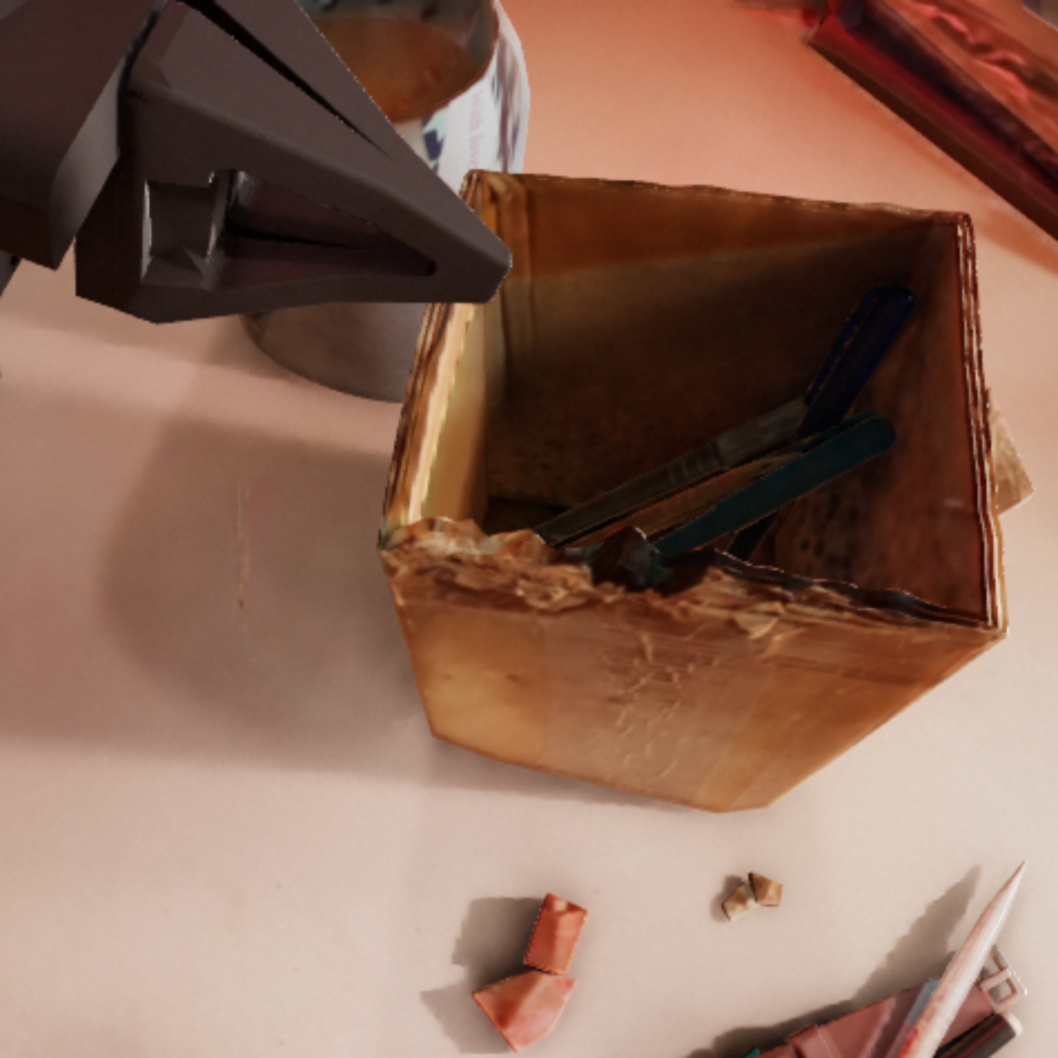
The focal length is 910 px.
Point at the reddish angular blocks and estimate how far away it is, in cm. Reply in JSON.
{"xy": [553, 949], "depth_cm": 28.5}
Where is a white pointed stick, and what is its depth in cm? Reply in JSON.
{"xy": [921, 1054], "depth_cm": 27.2}
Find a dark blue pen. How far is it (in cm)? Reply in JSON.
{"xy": [831, 399], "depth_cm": 25.1}
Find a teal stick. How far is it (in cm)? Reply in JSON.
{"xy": [851, 433], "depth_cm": 23.6}
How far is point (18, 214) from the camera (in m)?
0.14
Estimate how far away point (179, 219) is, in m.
0.18
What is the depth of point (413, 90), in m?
0.39
